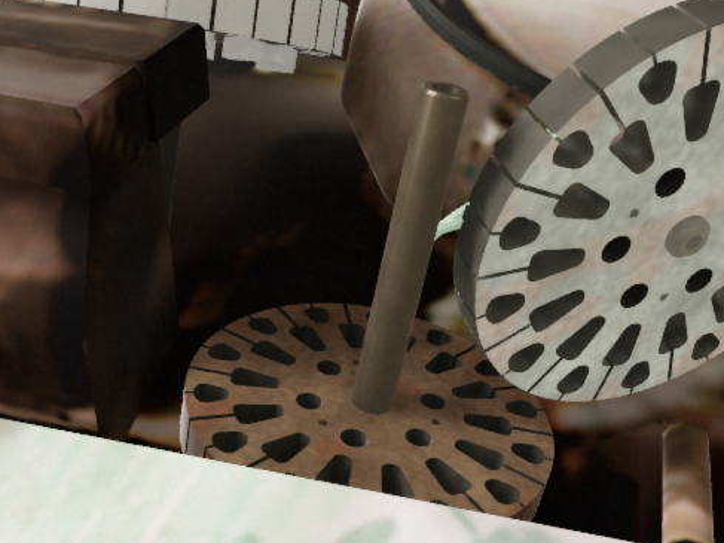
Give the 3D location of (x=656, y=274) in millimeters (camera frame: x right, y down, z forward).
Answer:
(86, 1, 273)

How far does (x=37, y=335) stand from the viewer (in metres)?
0.26

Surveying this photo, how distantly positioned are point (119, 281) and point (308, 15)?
10.9 centimetres

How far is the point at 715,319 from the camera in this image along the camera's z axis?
30.3 cm

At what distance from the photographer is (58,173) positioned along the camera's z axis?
0.789ft

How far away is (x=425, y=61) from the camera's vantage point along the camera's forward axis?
292 mm

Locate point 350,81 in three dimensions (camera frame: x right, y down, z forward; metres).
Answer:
(-0.004, -0.068, 0.335)

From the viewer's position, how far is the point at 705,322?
0.978 ft

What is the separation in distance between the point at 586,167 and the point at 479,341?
60 mm

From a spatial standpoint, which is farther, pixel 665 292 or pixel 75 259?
pixel 665 292

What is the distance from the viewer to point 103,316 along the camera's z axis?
266 millimetres

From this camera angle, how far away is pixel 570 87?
0.23 metres

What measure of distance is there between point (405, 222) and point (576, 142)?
0.158 feet

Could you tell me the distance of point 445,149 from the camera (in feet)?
0.75

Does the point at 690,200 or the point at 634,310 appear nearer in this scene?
the point at 690,200

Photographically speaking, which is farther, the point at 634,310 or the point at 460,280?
the point at 634,310
